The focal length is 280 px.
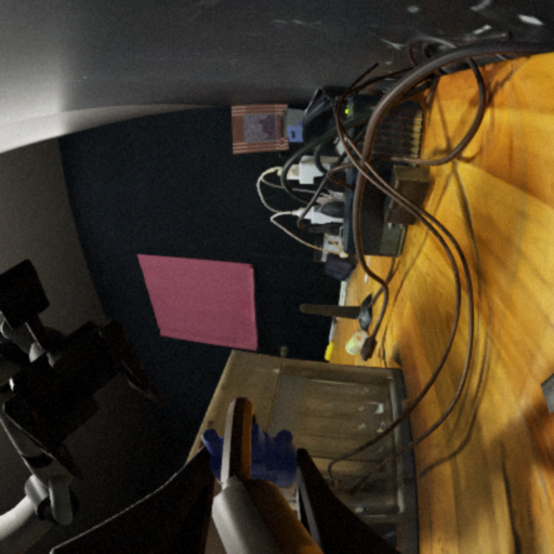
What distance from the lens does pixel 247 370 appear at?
0.263 meters

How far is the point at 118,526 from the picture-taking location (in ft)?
0.135

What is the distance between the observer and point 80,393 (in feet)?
0.653

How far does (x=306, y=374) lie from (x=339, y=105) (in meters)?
0.242

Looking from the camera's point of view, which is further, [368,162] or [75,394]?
[75,394]

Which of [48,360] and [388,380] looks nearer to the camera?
[48,360]

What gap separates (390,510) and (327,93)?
60.3cm

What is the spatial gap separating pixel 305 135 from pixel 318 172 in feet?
1.172

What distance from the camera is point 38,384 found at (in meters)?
0.170

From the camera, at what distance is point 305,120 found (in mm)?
594

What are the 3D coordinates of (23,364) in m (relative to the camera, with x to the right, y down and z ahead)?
(-0.270, 0.093, 0.208)

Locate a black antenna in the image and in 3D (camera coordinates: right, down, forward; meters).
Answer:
(366, 314), at (0.150, 0.063, 0.460)

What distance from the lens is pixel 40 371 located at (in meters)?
0.172

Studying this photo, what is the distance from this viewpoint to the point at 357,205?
0.710 feet

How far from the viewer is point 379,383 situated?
0.860 ft

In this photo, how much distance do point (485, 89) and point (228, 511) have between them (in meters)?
0.200

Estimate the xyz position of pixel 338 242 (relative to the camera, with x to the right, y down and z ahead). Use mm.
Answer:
(159, -88, 725)

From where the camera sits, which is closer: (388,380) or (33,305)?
(33,305)
